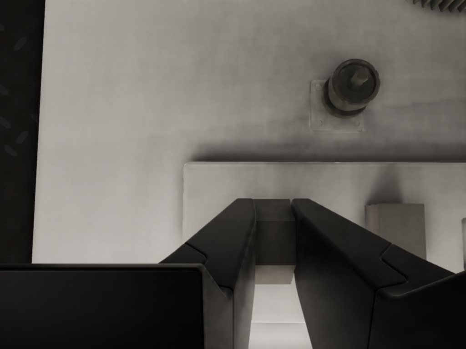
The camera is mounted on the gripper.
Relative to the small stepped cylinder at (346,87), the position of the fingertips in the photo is lower.
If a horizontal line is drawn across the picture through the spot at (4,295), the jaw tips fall above it.
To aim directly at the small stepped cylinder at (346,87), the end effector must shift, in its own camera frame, up.
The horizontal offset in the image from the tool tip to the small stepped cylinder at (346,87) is 24 millimeters to the right.
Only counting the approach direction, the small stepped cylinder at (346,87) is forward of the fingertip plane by 31 millimeters.
